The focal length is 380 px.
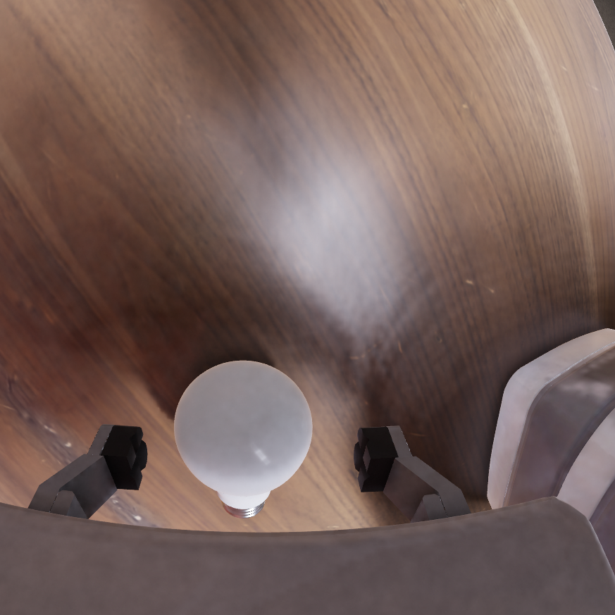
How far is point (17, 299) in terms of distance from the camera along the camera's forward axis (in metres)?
0.14

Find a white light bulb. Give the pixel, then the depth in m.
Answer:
(244, 457), 0.124 m

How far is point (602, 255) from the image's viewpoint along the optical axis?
0.713 feet

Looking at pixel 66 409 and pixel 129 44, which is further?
pixel 66 409

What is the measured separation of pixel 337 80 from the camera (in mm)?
149

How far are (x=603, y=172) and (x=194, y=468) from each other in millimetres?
309

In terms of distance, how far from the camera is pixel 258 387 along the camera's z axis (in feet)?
0.45

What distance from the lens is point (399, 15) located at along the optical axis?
144 mm

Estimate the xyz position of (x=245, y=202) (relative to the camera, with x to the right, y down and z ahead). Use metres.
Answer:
(-0.026, -0.045, 0.156)

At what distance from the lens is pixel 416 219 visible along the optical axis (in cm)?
17.6

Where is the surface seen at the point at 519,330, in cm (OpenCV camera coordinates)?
(13.6, 1.1, 21.4)

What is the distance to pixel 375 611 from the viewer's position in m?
0.06

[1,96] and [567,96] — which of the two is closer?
[1,96]

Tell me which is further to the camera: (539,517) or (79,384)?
(79,384)

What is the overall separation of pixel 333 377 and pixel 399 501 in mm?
86

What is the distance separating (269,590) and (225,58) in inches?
7.22

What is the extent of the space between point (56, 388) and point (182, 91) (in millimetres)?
155

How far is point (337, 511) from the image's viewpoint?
22.4 cm
